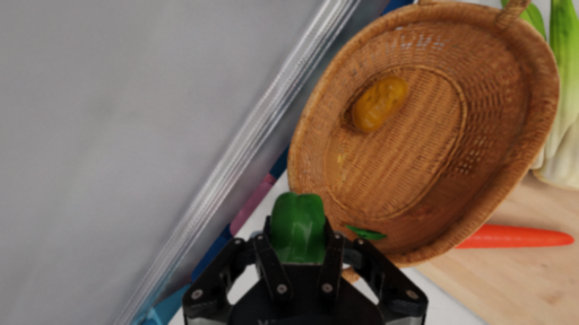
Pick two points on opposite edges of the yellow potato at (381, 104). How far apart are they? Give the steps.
True size ≈ 5.6 cm
Edge pixels: (367, 90), (392, 115)
Size in the image = √((392 − 367)² + (115 − 90)²) = 35 px
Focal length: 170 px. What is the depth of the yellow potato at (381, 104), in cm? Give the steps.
Depth = focal length × true size ÷ size in the image = 170 × 5.6 ÷ 35 = 27.2 cm
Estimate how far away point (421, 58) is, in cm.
27.9
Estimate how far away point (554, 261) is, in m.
0.226
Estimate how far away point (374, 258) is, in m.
0.124
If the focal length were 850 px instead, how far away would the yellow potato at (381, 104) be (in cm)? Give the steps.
Depth = focal length × true size ÷ size in the image = 850 × 5.6 ÷ 35 = 136.0 cm
